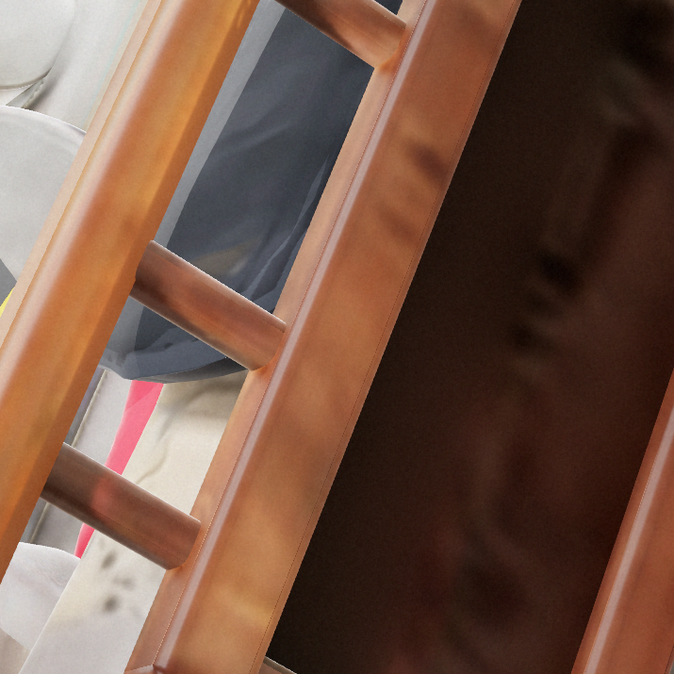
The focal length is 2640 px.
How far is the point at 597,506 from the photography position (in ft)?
2.94

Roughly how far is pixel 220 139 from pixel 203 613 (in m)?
0.24

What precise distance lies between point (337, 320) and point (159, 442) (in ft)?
0.48

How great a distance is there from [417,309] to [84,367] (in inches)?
5.21

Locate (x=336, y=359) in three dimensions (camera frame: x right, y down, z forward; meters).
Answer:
(0.000, 0.007, 0.833)

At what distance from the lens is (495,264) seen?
896mm

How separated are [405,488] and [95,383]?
74.3 cm

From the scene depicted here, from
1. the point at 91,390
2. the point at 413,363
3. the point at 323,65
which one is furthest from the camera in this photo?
the point at 91,390

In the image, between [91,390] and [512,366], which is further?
[91,390]

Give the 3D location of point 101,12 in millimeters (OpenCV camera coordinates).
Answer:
(-194, -267, 2180)

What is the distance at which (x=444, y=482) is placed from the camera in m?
0.87

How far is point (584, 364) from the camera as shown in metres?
0.91

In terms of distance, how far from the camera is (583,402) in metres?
0.90

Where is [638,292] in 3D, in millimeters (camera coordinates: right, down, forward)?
(105, -15, 925)

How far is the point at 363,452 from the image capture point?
852 millimetres

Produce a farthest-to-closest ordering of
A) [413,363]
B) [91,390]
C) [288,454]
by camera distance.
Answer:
[91,390] → [413,363] → [288,454]

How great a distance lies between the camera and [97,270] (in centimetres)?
79.9

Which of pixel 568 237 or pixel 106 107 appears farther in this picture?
pixel 568 237

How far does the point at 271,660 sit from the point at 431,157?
0.18 meters

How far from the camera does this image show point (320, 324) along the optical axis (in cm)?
83.3

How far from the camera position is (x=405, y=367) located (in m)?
0.87

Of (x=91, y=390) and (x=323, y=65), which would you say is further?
(x=91, y=390)

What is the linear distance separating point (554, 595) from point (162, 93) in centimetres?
21.2
